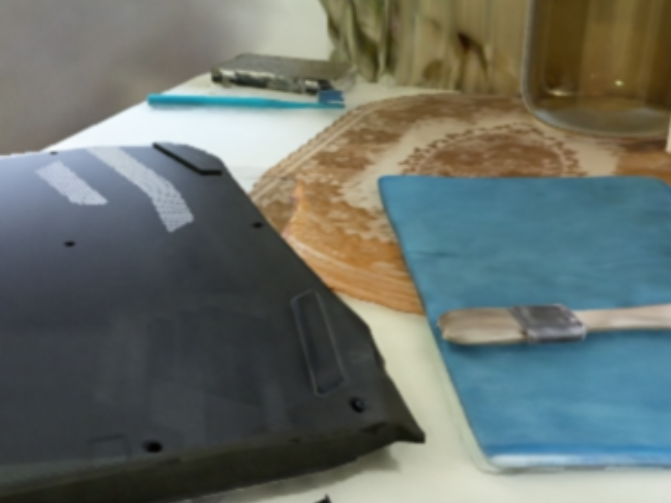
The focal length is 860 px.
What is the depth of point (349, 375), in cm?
34.3
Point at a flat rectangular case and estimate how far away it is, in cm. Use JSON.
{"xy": [295, 75], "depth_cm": 83.4}
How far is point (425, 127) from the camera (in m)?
0.73
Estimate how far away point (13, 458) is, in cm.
29.9
